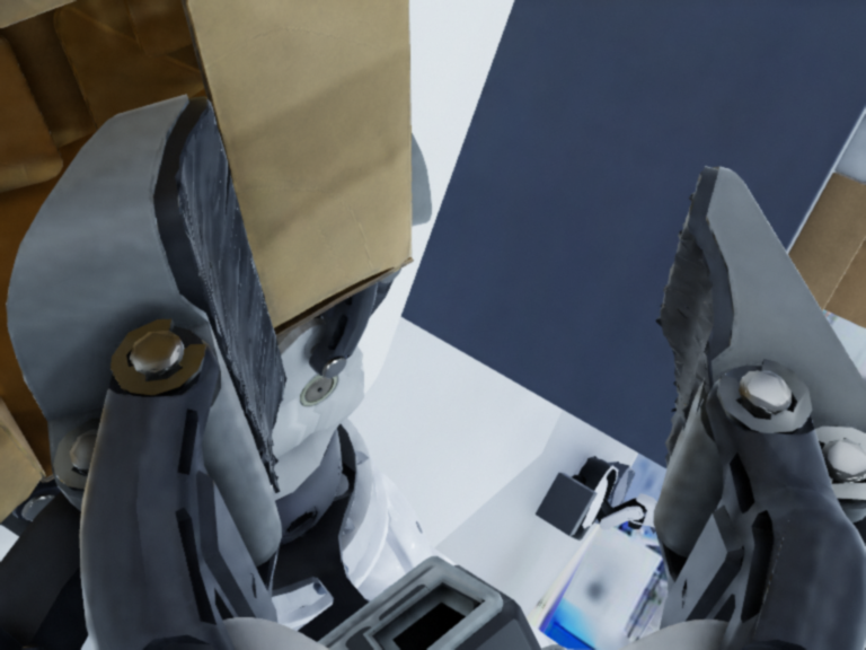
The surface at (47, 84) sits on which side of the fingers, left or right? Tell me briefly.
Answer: Left.
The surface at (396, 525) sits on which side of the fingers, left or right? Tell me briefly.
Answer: Left.
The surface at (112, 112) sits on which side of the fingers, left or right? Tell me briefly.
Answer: Left.
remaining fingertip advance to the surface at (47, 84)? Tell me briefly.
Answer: 2.1 in more.
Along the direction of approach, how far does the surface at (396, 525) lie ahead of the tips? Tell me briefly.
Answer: 1.6 in from the fingertips.
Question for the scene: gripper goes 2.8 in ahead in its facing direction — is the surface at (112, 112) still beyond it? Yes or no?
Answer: No
